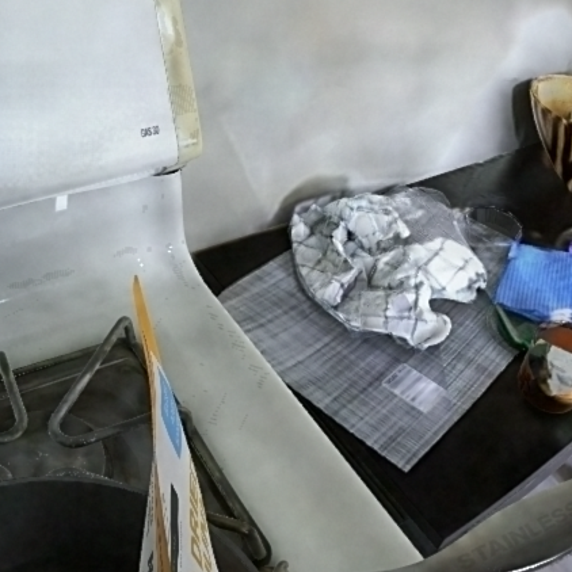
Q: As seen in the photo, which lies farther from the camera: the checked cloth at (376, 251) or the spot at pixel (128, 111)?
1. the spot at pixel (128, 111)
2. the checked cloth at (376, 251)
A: 2.
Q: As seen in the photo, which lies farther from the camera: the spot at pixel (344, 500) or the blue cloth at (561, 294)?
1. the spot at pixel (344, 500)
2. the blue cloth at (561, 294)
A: 2.
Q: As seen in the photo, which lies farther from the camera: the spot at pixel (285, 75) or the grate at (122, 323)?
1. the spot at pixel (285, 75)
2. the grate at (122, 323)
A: 1.
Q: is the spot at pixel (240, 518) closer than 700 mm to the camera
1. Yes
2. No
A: 1.
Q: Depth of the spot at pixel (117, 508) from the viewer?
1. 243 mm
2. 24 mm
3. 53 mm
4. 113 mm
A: 1.
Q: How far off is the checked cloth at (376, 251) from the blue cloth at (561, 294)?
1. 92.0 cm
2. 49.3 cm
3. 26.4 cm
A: 3.
